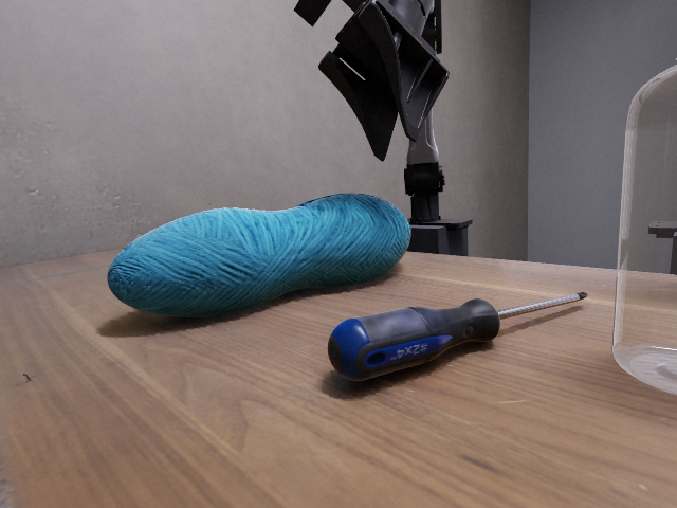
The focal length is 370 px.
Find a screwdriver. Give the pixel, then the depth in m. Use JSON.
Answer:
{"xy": [378, 354], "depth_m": 0.198}

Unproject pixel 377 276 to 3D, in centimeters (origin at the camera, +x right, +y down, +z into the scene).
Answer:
(4.2, 2.5, 40.2)

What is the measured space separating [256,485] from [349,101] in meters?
0.358

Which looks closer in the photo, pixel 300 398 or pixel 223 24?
pixel 300 398

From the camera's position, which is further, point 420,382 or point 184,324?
point 184,324

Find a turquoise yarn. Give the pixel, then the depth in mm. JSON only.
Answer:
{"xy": [262, 259], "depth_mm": 320}

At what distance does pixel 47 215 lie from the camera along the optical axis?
0.750 m

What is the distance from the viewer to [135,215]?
2.848ft

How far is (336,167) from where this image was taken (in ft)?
4.357

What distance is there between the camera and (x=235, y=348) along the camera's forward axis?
26.2 centimetres

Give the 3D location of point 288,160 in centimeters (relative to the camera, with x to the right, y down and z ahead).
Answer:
(-16.1, -29.9, 117.2)

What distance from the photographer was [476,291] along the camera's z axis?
1.118 feet

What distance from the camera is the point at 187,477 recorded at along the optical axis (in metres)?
0.147

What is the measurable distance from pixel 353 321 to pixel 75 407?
0.162 metres

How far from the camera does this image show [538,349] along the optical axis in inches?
8.83

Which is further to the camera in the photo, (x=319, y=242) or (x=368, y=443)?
(x=319, y=242)

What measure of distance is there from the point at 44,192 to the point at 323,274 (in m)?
0.710

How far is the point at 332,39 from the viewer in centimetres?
127.0

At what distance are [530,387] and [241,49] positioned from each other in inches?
44.25
